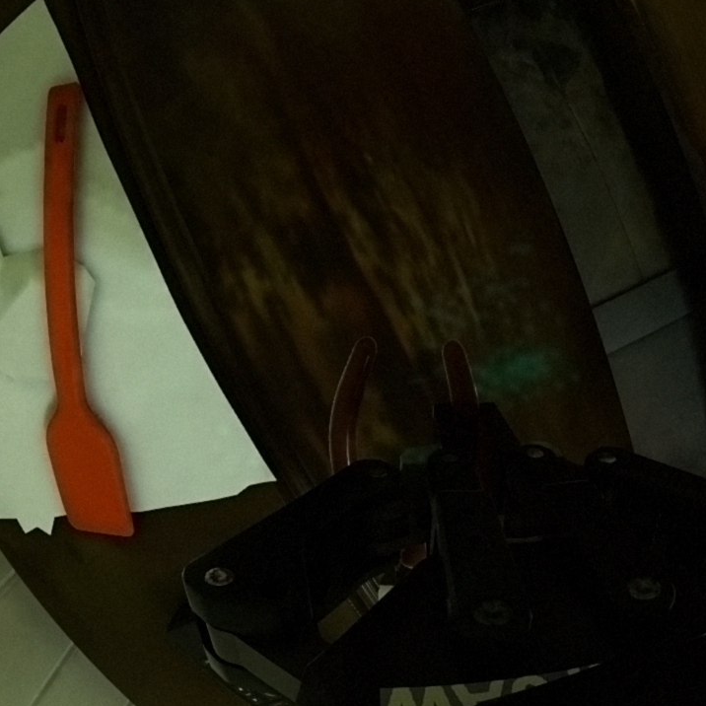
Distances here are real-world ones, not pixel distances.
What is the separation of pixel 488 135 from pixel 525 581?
376 mm

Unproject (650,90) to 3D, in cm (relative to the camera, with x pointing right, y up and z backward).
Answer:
(33.2, 29.1, -42.8)

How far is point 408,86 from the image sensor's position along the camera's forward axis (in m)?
0.323

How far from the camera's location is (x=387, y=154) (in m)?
0.305

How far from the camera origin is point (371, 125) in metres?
0.299

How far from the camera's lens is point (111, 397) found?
0.825 feet

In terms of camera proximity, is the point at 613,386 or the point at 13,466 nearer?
the point at 13,466

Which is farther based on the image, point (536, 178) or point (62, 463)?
point (536, 178)

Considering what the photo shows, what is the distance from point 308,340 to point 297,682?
205 millimetres

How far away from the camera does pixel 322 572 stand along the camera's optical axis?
0.103 meters

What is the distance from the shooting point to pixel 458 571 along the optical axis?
0.245ft

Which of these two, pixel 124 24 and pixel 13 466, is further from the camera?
pixel 13 466

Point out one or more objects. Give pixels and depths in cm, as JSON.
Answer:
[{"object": "red spatula", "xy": [87, 474], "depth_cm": 25.7}]

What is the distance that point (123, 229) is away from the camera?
22.5 cm

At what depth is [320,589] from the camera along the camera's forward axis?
103mm

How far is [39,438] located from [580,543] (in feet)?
0.994

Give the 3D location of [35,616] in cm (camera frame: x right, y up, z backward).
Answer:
(-27.7, -23.3, -32.8)

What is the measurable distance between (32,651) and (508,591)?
43.7 centimetres
